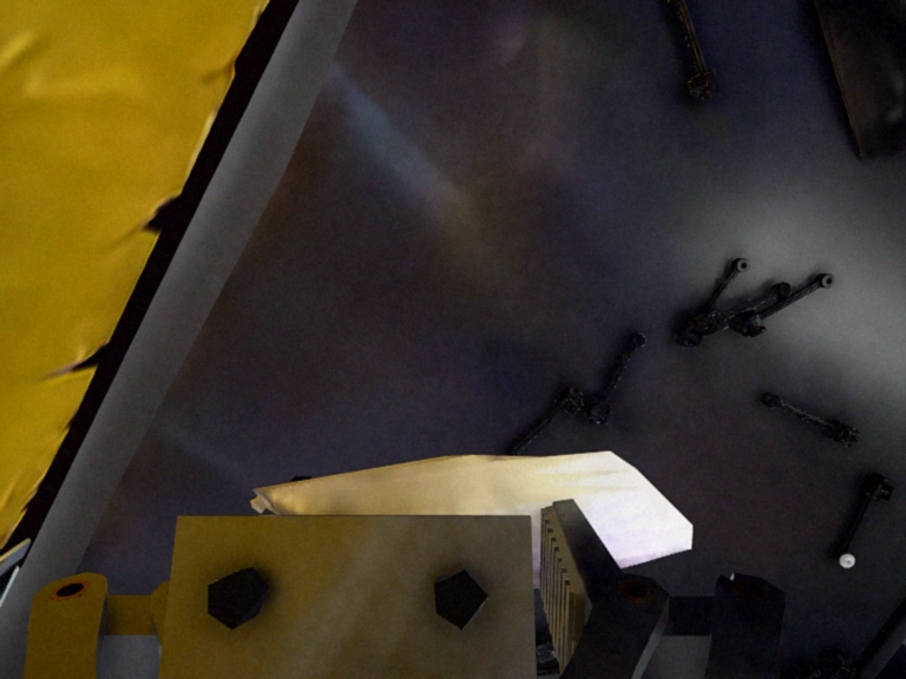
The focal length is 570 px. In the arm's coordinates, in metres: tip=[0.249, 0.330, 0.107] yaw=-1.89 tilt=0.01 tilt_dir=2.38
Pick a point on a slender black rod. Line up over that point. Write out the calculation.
Slender black rod: pixel (872, 483)
Where the gripper would land: (438, 398)
Offset right in the picture ≈ 0.218 m
Offset up in the picture ≈ -0.042 m
Picture right, in the arm's axes = (cos(yaw), sin(yaw)) = (cos(-1.89), sin(-1.89)) = (-0.314, -0.949)
Picture up, in the arm's axes = (-sin(yaw), cos(yaw)) = (0.949, -0.314)
Move = offset right × picture right + offset up × picture up = 0.218 × (-0.314, -0.949) + (-0.042) × (0.949, -0.314) = (-0.108, -0.194) m
Goal = tip + move = (0.249, 0.330) + (-0.108, -0.194) = (0.141, 0.136) m
Distance to move = √((-0.108)² + (-0.194)²) = 0.222 m
Lined up before moving (within 0.02 m)? 0.222 ≥ 0.02, so no
